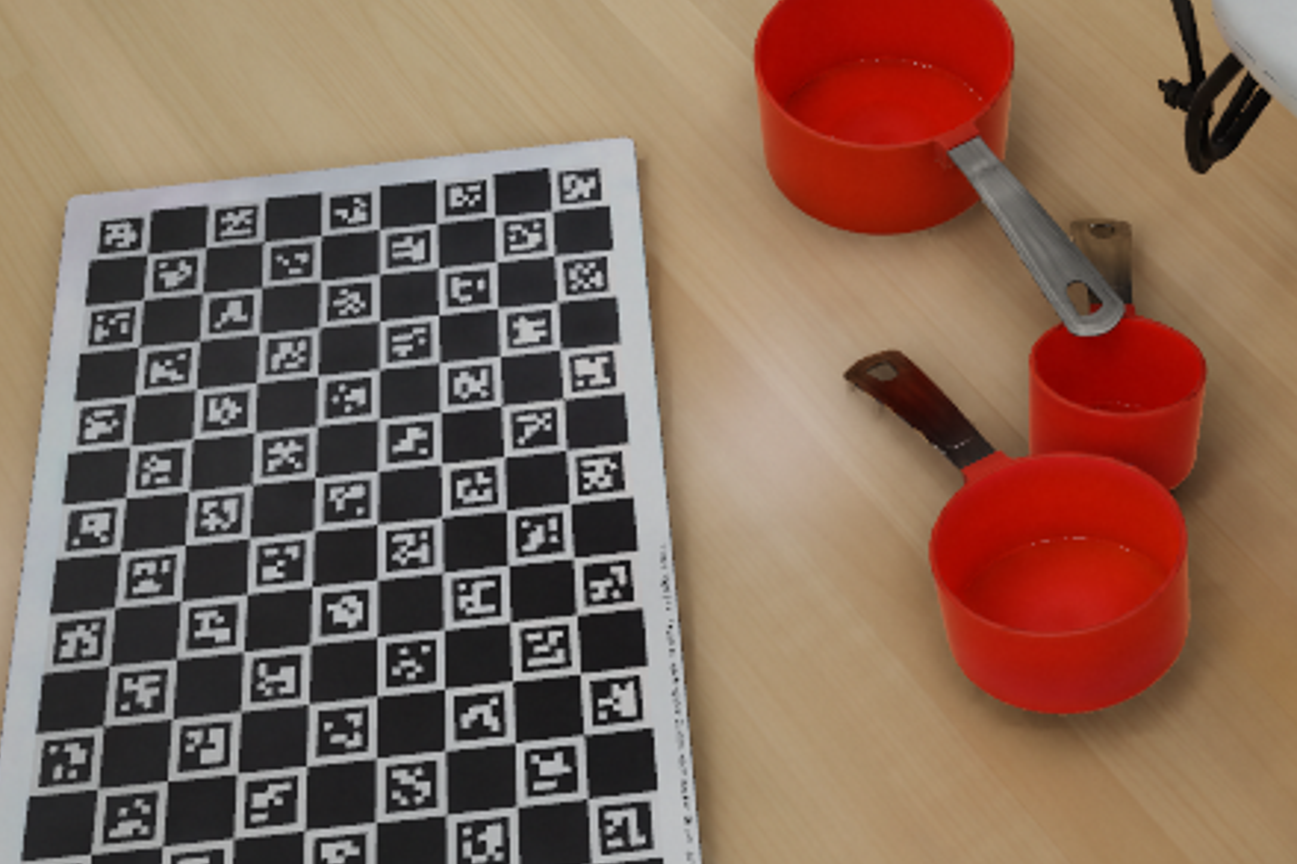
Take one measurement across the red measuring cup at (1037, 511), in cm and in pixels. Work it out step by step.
Real size ~ 6.8 cm
Opposite edges: (929, 554), (1143, 471)
Size in pixels = sqrt((1143 - 929)**2 + (554 - 471)**2) = 230 px
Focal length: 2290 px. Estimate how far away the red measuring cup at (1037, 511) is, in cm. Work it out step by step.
Depth = focal length * real size / size in pixels = 2290 * 6.8 / 230 = 67.7 cm
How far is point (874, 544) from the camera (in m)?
0.70
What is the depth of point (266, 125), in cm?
82.8
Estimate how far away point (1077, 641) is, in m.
0.62
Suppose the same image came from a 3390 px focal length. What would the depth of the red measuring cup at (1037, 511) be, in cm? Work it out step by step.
Depth = focal length * real size / size in pixels = 3390 * 6.8 / 230 = 100.2 cm
